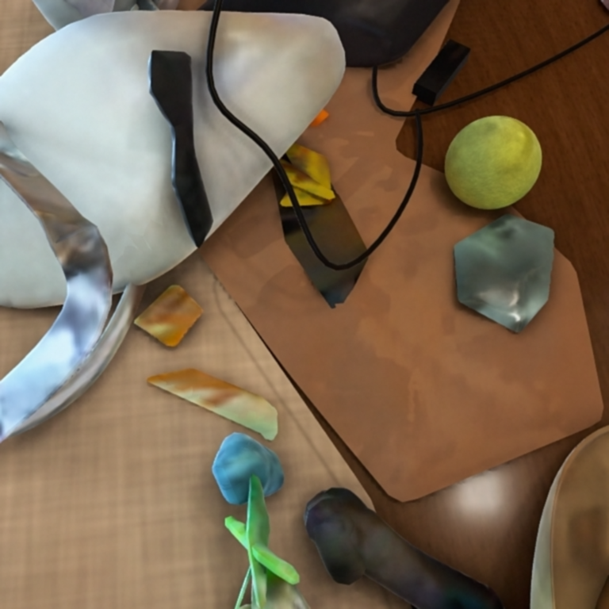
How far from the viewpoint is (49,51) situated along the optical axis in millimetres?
401

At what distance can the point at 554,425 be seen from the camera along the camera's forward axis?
15.27 inches

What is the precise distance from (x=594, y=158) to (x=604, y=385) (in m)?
0.184

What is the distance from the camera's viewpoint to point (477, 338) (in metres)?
0.411

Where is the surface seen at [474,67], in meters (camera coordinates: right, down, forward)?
(0.140, -0.196, 0.524)

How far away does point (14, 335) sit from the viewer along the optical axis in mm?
414

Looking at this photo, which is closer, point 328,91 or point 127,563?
point 127,563

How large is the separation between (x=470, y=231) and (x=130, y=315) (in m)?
0.237

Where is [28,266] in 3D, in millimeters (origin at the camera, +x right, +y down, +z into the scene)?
(-174, -24, 402)

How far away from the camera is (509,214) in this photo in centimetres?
44.8

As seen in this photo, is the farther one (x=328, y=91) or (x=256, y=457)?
(x=328, y=91)

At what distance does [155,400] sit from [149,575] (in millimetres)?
101

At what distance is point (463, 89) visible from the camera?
0.514m

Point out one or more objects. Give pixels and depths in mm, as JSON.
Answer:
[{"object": "yellow green ball", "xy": [511, 166], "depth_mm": 413}, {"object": "small flat orange slab", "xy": [181, 316], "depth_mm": 410}, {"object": "long flat angular slab", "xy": [246, 404], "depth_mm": 391}, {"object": "shiny grey polygon", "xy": [517, 268], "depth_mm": 425}]

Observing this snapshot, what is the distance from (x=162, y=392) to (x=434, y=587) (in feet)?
0.637

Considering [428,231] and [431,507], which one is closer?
[431,507]

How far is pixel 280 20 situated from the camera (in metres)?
0.387

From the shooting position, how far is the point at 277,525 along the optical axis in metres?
0.365
